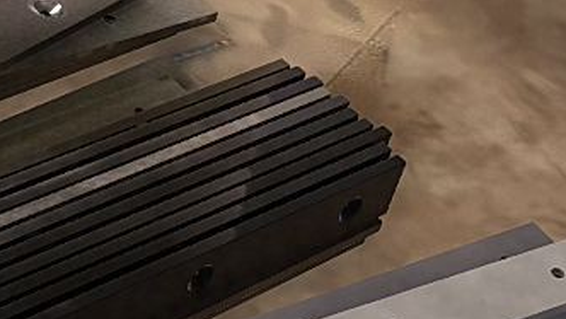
depth reading for point (411, 318) (centimetres) = 60.7
distance point (9, 36) to point (34, 220) (centimetres) = 10.5
distance from point (120, 260) to point (234, 139) (centimetres) = 7.0
point (120, 260) camera depth (centimetres) = 59.5
